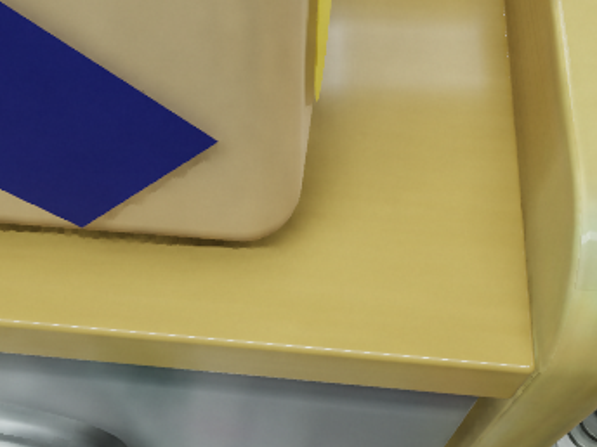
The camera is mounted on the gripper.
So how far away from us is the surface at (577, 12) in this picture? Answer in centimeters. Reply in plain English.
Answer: In camera coordinates, the surface at (577, 12) has a depth of 9.7 centimeters.
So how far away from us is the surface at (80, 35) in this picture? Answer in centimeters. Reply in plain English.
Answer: In camera coordinates, the surface at (80, 35) has a depth of 6.2 centimeters.
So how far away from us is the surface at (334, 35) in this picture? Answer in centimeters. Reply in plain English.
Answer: In camera coordinates, the surface at (334, 35) has a depth of 12.2 centimeters.
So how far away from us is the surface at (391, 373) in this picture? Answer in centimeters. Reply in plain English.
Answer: In camera coordinates, the surface at (391, 373) has a depth of 9.3 centimeters.
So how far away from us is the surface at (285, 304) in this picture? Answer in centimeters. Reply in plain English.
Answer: In camera coordinates, the surface at (285, 304) has a depth of 9.3 centimeters.
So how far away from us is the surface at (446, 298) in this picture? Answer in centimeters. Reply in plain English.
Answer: In camera coordinates, the surface at (446, 298) has a depth of 9.3 centimeters.
